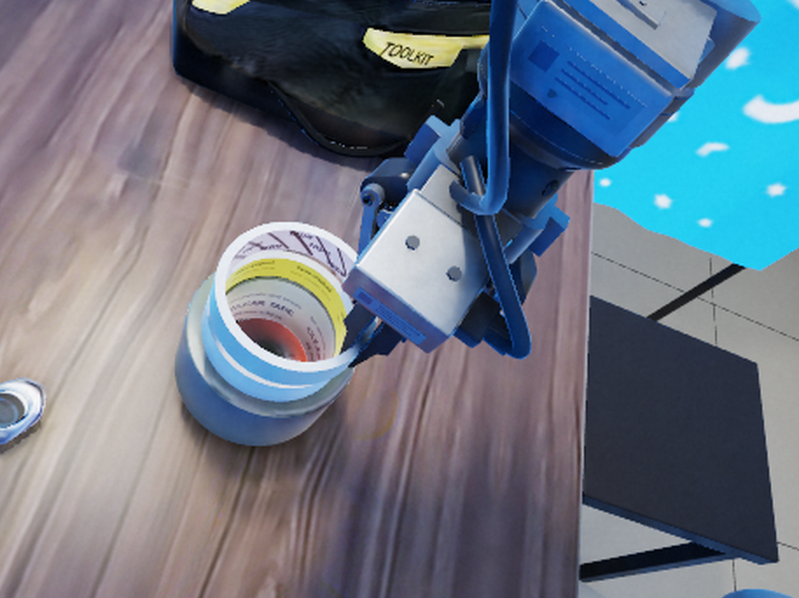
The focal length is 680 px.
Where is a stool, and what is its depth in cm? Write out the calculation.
Pixel: (653, 422)
Edge pixels: (679, 568), (687, 334)
Size in the image = sqrt((687 - 679)^2 + (568 - 334)^2) = 234 px
Real size ≈ 36.8 cm
Depth = focal length * real size / size in the image = 680 * 36.8 / 234 = 106.9 cm
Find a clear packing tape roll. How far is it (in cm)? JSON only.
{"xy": [249, 420], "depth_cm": 42.1}
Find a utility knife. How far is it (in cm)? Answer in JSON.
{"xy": [18, 401], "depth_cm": 41.9}
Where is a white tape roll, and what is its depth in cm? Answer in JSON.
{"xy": [238, 340], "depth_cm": 35.9}
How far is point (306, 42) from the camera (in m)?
0.528
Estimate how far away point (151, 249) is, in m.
0.508
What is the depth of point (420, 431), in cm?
51.7
